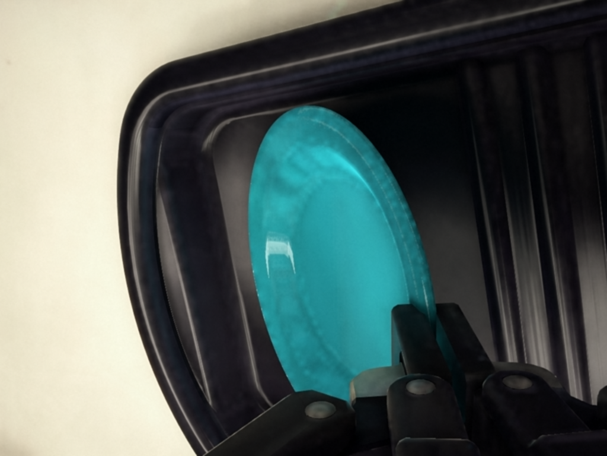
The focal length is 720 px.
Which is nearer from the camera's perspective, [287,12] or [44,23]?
[287,12]

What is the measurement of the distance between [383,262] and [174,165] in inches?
3.72

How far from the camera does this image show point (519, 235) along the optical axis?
0.205 meters

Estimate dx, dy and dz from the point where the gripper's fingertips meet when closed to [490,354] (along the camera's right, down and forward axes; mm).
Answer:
(29, 12, 47)

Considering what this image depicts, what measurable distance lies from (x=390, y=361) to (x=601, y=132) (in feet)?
0.267

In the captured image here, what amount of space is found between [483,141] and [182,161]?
0.106 m

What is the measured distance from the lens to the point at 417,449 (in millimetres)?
101

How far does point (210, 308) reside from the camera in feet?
0.860

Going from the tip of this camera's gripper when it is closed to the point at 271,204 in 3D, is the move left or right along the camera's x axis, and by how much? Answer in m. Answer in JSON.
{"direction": "left", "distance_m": 0.039}

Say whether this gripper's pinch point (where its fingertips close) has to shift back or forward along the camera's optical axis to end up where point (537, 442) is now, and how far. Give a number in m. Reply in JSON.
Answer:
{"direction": "back", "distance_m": 0.068}

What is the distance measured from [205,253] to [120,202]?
0.115 feet

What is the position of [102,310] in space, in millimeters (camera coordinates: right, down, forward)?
(-88, 36, 318)

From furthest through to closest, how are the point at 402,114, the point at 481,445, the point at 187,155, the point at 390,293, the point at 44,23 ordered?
the point at 44,23 → the point at 187,155 → the point at 402,114 → the point at 390,293 → the point at 481,445

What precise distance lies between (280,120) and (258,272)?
5.9cm

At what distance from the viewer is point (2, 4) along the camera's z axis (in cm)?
30.3

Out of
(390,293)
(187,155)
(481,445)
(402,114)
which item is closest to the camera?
(481,445)

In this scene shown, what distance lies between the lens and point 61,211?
0.317 metres

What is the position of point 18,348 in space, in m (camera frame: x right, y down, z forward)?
(-0.142, 0.060, 0.361)

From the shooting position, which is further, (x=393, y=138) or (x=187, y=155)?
(x=187, y=155)

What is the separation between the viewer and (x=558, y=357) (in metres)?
0.206

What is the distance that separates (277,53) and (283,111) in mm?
38

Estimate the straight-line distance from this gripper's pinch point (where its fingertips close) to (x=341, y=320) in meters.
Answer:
0.047

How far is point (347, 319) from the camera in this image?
0.213m

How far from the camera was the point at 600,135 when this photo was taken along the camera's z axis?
0.610ft

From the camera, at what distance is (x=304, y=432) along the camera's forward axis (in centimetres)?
11.5

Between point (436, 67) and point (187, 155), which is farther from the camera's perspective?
point (187, 155)

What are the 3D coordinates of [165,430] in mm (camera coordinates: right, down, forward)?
(-61, 89, 316)
